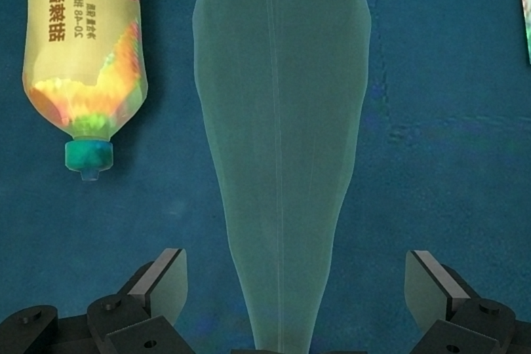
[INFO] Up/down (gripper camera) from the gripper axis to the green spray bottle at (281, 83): up
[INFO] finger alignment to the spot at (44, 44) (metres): 0.134 left, 0.096 up
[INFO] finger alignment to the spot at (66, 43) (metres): 0.122 left, 0.096 up
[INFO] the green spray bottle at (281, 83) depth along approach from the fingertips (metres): 0.037
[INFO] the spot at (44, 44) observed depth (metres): 0.200
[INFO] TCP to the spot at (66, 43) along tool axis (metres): 0.061
